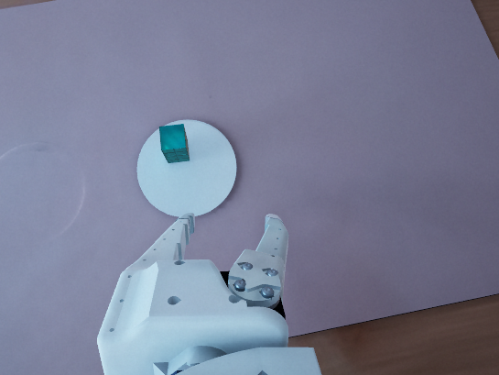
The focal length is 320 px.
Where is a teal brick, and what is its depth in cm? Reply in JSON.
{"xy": [170, 145], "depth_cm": 24.4}
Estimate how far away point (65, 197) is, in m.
0.28
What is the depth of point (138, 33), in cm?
32.2
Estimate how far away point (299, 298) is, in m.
0.26
